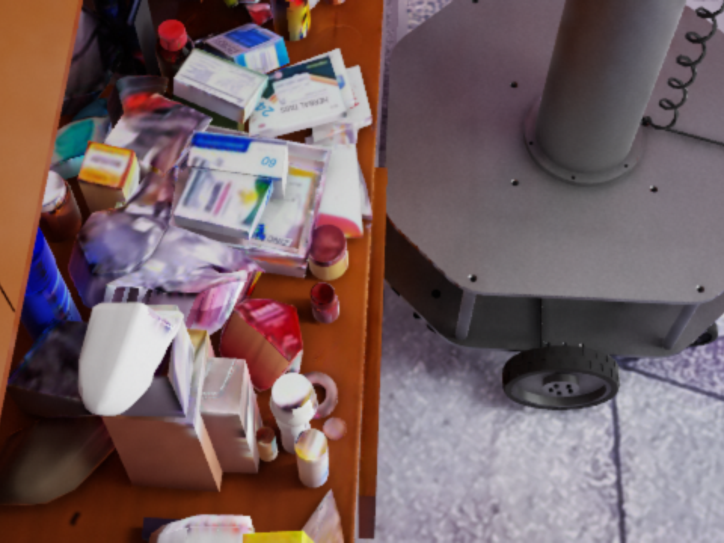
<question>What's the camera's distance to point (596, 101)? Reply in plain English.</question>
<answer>1.72 m.</answer>
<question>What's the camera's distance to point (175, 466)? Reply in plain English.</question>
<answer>1.11 m.</answer>
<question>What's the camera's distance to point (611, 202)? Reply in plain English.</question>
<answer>1.88 m.</answer>
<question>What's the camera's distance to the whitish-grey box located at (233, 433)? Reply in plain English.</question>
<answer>1.07 m.</answer>
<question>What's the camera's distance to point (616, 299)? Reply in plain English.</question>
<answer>1.81 m.</answer>
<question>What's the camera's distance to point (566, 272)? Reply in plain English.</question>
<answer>1.83 m.</answer>
